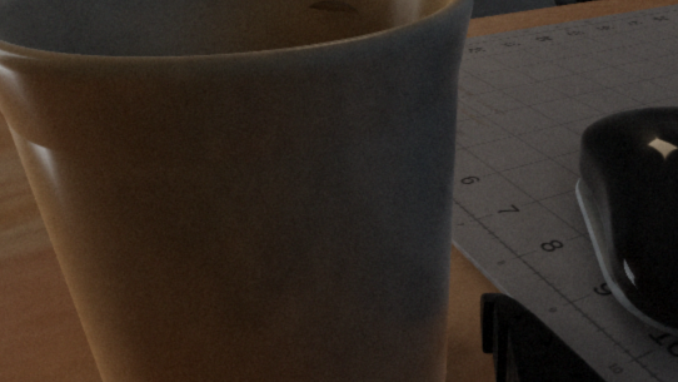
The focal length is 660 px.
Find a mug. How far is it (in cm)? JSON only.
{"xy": [238, 104], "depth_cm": 7.9}
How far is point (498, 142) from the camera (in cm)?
28.0
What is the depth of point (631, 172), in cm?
19.3
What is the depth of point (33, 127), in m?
0.086
